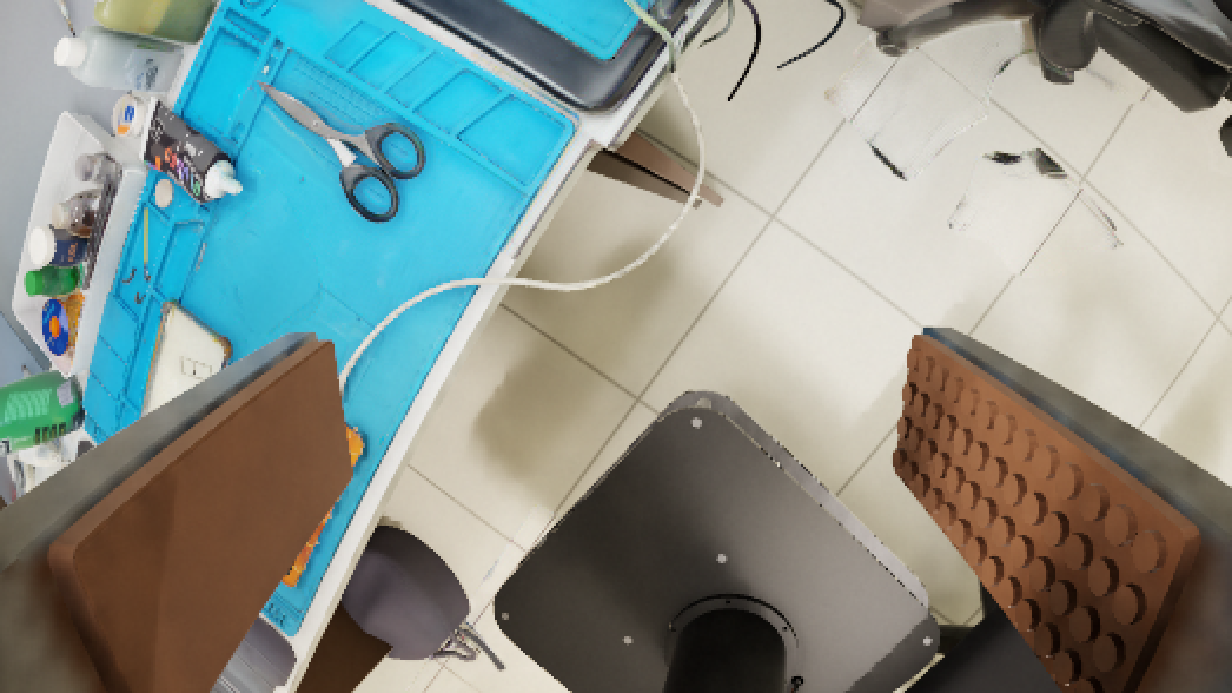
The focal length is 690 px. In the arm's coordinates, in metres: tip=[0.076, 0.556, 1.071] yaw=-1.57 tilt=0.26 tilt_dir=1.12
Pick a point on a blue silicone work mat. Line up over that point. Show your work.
Blue silicone work mat: pixel (467, 111)
Going straight down, the gripper lands at: (761, 250)
Offset right in the picture ≈ -0.161 m
Offset up in the picture ≈ 0.101 m
Picture right, in the arm's axes = (cos(yaw), sin(yaw)) = (cos(-1.57), sin(-1.57)) = (0.001, -1.000)
Picture up, in the arm's axes = (-sin(yaw), cos(yaw)) = (1.000, 0.001)
Move = offset right * picture right + offset up * picture up = -0.161 * (0.001, -1.000) + 0.101 * (1.000, 0.001) = (0.101, 0.161) m
New position = tip + move = (0.076, 0.556) + (0.101, 0.161) = (0.177, 0.717) m
Length of the move = sqrt(0.101^2 + 0.161^2) = 0.190 m
Lined up already (within 0.02 m)? 0.190 >= 0.02, so no
